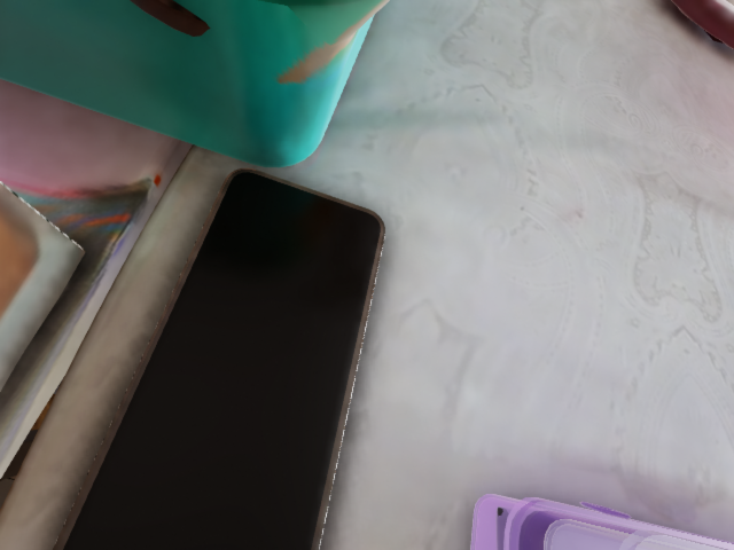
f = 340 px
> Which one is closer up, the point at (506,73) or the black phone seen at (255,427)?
The black phone seen at (255,427).
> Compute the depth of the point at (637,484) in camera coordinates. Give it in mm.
153 millimetres.
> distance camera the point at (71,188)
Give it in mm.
140 millimetres.
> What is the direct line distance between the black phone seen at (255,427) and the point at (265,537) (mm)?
30 millimetres.
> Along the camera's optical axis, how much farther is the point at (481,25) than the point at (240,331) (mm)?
127 millimetres.
